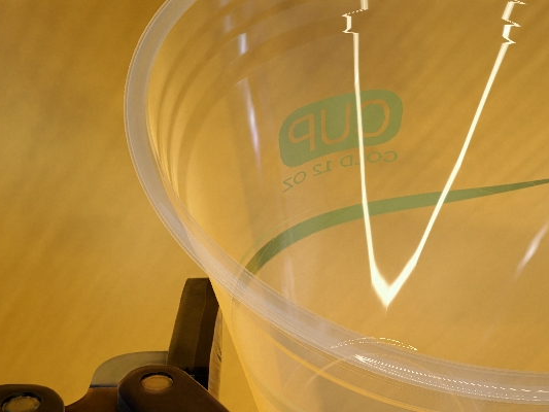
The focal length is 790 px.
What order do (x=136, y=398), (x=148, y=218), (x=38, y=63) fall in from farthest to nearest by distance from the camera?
(x=148, y=218), (x=38, y=63), (x=136, y=398)

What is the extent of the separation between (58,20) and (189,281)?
2.36 inches

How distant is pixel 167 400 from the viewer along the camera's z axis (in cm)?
11.1

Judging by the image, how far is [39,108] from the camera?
0.575 ft

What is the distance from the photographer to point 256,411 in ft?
0.808

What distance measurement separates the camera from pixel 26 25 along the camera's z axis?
16.2 cm

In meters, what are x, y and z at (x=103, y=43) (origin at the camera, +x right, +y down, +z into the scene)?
(-0.036, -0.034, 0.165)

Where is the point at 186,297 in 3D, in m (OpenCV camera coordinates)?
(-0.017, 0.018, 0.151)

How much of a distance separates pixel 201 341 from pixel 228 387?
0.111 metres

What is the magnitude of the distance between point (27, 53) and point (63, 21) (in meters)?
0.011

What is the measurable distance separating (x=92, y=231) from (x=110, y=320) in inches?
1.31

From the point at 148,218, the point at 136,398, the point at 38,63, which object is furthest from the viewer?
the point at 148,218

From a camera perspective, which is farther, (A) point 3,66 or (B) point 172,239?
(B) point 172,239

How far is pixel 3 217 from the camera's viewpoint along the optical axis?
195 mm

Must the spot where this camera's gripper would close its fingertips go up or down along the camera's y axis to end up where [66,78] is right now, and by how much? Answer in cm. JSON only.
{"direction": "up", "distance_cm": 4.9}

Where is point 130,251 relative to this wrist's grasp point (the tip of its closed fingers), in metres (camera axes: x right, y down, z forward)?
(-0.063, -0.010, 0.031)

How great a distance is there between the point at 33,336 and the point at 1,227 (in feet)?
0.135

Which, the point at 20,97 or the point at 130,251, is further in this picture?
the point at 130,251

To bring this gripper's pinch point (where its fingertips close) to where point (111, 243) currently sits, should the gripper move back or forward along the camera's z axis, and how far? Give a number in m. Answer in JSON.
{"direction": "forward", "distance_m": 0.029}

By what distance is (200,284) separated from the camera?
0.154 meters

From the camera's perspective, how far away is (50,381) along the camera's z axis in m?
0.236

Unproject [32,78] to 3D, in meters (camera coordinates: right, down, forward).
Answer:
(-0.052, -0.027, 0.170)

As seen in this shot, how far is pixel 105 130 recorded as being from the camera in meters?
0.179

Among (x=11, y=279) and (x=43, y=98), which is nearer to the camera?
(x=43, y=98)

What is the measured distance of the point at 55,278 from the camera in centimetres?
20.9

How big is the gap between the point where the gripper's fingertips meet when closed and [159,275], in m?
0.067
